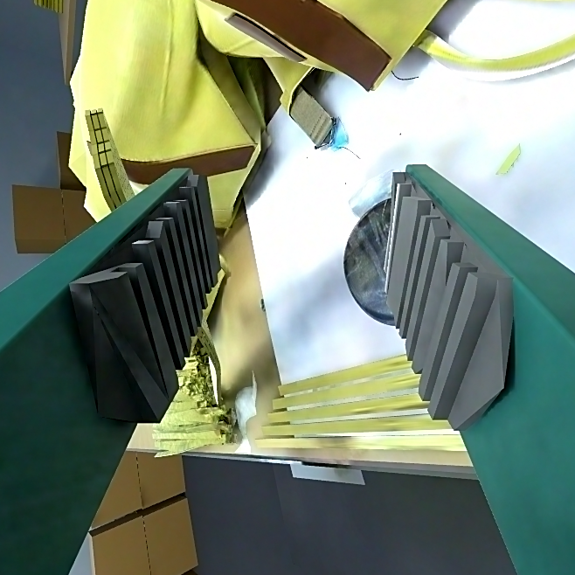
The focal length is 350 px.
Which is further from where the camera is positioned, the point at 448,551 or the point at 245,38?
the point at 448,551

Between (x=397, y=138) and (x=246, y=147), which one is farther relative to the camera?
(x=246, y=147)

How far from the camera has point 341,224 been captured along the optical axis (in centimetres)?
40.5

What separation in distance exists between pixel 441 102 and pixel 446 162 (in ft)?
0.172

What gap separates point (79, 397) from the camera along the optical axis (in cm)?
3.7

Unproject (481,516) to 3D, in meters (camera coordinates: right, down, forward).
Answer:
(0.586, 0.694, 1.053)

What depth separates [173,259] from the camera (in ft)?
0.177

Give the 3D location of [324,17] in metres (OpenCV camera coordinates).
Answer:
(0.026, -0.188, 0.237)

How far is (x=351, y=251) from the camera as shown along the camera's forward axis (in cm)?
30.7

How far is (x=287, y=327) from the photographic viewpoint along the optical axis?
1.671 feet

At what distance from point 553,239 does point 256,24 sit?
0.260 meters

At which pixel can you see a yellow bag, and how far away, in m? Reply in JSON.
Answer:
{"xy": [343, 19], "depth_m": 0.242}

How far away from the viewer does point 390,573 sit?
53.60 inches

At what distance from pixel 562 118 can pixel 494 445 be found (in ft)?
0.931

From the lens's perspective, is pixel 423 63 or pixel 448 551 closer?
pixel 423 63

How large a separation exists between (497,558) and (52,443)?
1.413 metres

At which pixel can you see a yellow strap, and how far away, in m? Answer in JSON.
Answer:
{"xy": [395, 441], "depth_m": 0.362}

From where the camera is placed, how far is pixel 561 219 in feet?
0.767

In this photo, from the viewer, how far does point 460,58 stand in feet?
0.876
